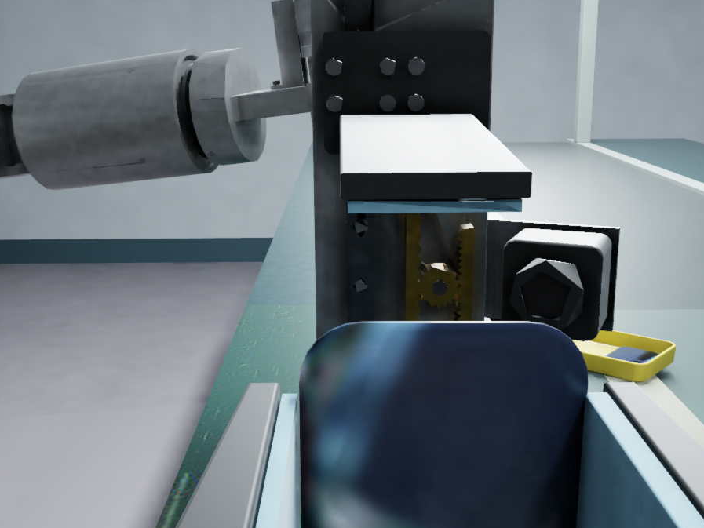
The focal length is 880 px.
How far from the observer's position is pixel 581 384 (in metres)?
0.115

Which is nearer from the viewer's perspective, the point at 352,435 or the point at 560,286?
the point at 352,435

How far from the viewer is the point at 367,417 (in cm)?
11.6

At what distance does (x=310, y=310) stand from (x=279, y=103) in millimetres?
483

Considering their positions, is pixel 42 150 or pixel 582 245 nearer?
pixel 582 245

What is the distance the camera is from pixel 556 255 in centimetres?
21.2

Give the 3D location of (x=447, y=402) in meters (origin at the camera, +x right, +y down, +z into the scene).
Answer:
(0.013, 0.018, 0.115)

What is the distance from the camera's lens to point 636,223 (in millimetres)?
1373

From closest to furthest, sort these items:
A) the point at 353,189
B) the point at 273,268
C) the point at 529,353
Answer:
the point at 529,353 < the point at 353,189 < the point at 273,268

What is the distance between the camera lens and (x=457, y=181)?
13.9cm

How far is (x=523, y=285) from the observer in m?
0.213

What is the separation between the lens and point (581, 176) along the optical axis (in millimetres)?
1897

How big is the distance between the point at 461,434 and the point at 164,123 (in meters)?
0.332

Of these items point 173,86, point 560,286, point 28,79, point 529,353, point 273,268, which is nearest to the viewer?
point 529,353

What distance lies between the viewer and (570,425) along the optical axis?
0.116 meters

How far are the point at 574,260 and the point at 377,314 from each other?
0.051m

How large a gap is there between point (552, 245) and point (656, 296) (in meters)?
0.798

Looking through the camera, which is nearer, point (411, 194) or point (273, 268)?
point (411, 194)

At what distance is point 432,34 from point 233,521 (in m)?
0.141

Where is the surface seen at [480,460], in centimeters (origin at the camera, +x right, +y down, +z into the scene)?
(1.7, 2.6, 11.7)

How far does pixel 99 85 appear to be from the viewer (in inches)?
16.88

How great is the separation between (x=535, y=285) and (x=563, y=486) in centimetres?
9.8

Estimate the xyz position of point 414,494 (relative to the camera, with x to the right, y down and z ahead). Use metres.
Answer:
(0.008, 0.031, 0.118)
